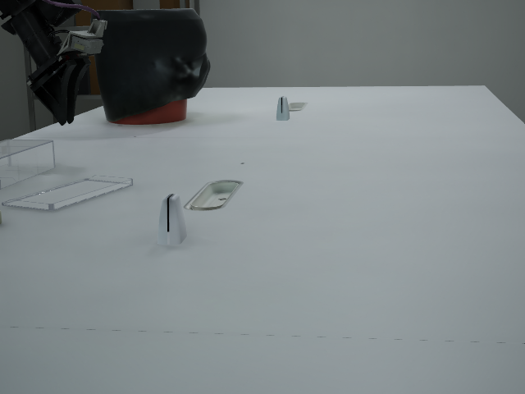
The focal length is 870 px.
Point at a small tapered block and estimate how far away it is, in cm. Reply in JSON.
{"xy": [175, 230], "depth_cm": 112.7}
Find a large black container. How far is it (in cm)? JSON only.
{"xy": [162, 80], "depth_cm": 224.2}
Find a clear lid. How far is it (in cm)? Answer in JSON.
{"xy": [52, 195], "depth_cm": 142.6}
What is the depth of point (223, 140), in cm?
198.1
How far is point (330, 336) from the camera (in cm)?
80.5
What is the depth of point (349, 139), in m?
1.966
